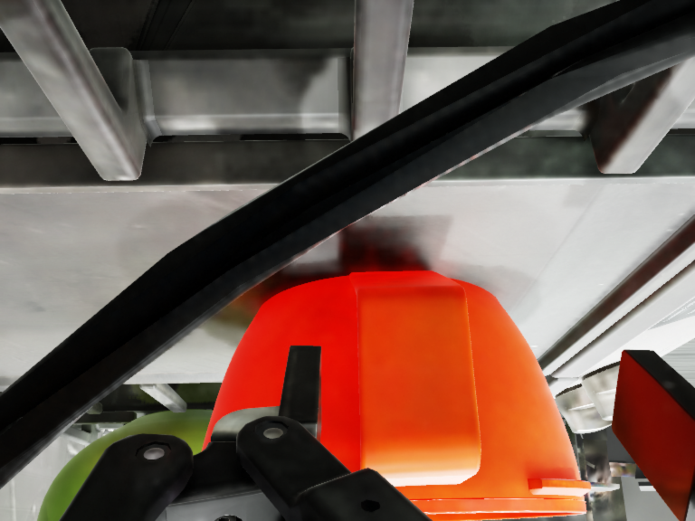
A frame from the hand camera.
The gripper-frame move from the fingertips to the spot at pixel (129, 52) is 3 inches to the left, 3 inches up and 0 inches forward.
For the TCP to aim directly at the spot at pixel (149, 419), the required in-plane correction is 6 inches to the left and 6 inches down.
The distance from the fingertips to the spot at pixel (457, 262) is 3 inches.
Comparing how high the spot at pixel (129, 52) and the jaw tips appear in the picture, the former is higher.
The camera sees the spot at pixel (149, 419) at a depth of 18 inches.
